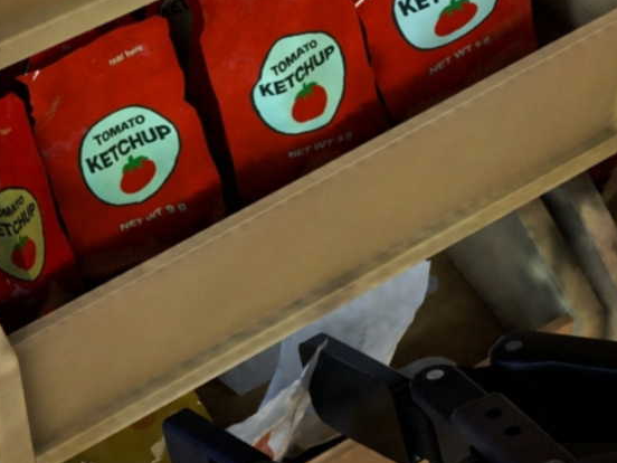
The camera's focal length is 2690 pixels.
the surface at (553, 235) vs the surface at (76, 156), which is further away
surface at (553, 235)
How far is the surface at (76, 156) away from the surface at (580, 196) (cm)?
16.2
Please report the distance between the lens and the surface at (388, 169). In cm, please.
56.0
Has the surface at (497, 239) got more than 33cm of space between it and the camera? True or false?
true
